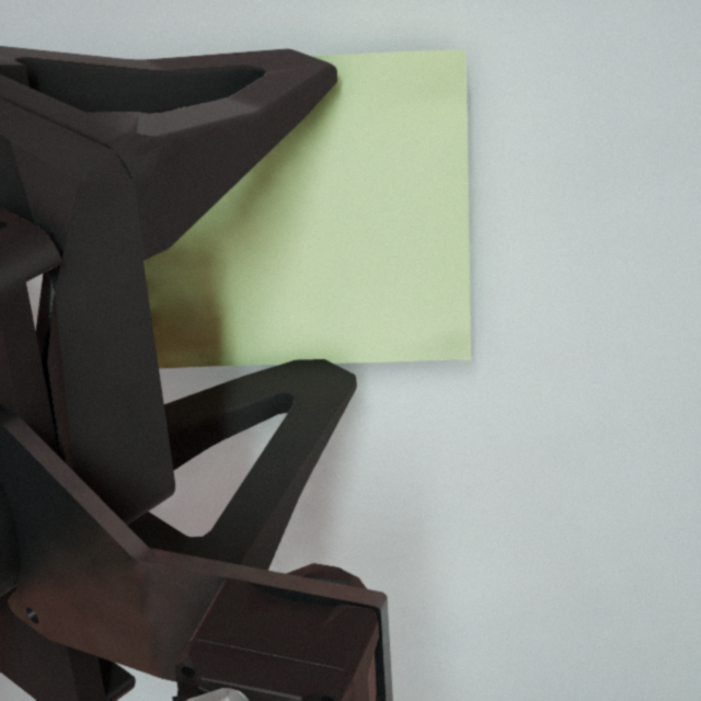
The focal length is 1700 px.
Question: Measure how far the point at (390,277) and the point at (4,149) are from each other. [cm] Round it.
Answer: 11 cm

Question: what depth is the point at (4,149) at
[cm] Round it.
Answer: 28 cm

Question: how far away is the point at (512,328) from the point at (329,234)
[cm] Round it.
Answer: 6 cm

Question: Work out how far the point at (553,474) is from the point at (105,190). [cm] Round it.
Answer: 19 cm

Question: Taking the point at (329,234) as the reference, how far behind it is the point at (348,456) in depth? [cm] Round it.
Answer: 6 cm

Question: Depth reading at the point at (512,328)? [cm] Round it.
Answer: 40 cm

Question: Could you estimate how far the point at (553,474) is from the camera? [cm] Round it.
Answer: 43 cm

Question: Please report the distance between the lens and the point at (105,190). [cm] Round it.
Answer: 27 cm

